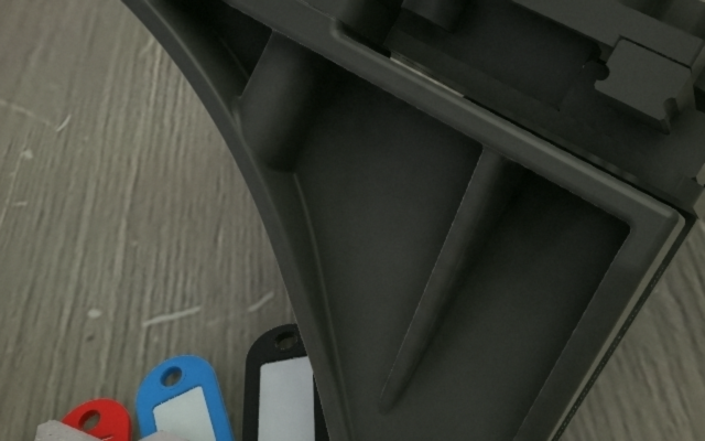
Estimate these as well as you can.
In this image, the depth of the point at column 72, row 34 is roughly 0.34 m.
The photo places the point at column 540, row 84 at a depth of 0.11 m.
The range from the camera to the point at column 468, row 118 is 0.10 m.
